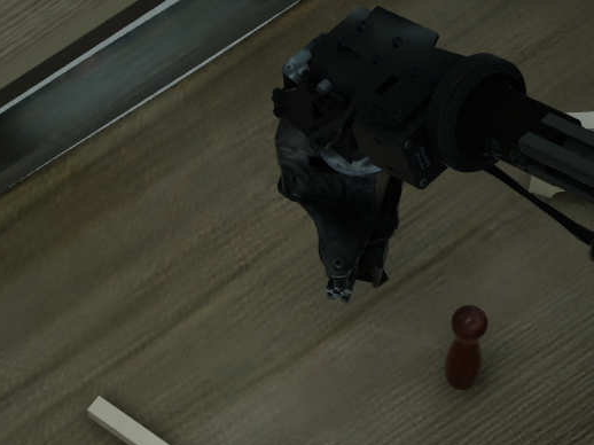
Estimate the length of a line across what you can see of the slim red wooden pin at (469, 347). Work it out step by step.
Real size ≈ 1.5 cm
Opposite edges: (450, 345), (480, 349)
Apparent size = √((480 − 450)² + (349 − 345)²) = 30 px
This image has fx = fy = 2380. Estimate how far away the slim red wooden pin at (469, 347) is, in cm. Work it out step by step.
Distance from the camera = focal length × real size / apparent size = 2380 × 1.5 / 30 = 119.0 cm
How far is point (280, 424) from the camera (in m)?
1.21
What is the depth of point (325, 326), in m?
1.24
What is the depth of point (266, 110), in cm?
129.7
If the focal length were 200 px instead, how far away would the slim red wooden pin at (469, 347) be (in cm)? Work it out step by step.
Distance from the camera = focal length × real size / apparent size = 200 × 1.5 / 30 = 10.0 cm
